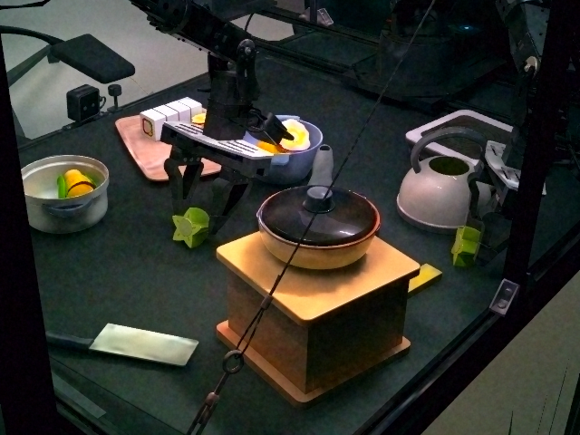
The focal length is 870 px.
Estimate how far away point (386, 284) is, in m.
0.839
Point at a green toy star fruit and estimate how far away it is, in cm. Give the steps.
Location: (196, 223)
Edges: (190, 207), (190, 248)
Size in pixels = 248 - 207 = 41 px
True size ≈ 5.0 cm
Depth = focal length · true size / size in pixels = 870 · 5.0 / 41 = 106.1 cm
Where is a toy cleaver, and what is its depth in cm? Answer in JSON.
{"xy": [169, 345], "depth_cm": 91.4}
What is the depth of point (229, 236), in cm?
110.7
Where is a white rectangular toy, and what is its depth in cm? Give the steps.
Location: (150, 120)
Edges: (146, 137), (154, 110)
Size in pixels = √((154 - 146)² + (137 - 110)²) = 28 px
True size ≈ 4.3 cm
Depth = focal length · true size / size in pixels = 870 · 4.3 / 28 = 133.6 cm
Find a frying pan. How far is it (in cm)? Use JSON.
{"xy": [332, 258], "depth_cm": 82.9}
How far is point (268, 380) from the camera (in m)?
0.872
